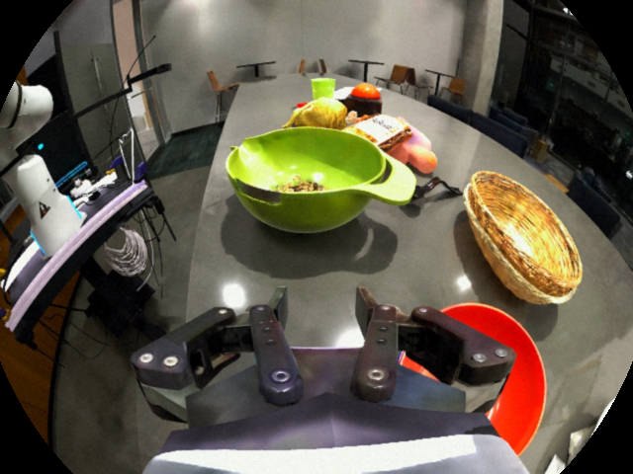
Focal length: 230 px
The scene depth at the green bowl at 346,196 is 21.0 cm.
From the viewpoint of this photo, the spot at pixel 67,149 is 55.9 cm away.
The wicker basket at 487,204 appears at a camera distance of 31.2 cm.
In this image, the depth of the spot at pixel 488,181 is roughly 30.7 cm.
Looking through the camera, the spot at pixel 553,250 is about 21.0 cm away.
The direct distance between the wicker basket at 487,204 and the green bowl at 346,196 works out to 27.3 cm.
The spot at pixel 350,109 lies at roughly 60.7 cm from the camera.
The spot at pixel 127,309 and the spot at pixel 553,250 sit about 112.1 cm from each other.
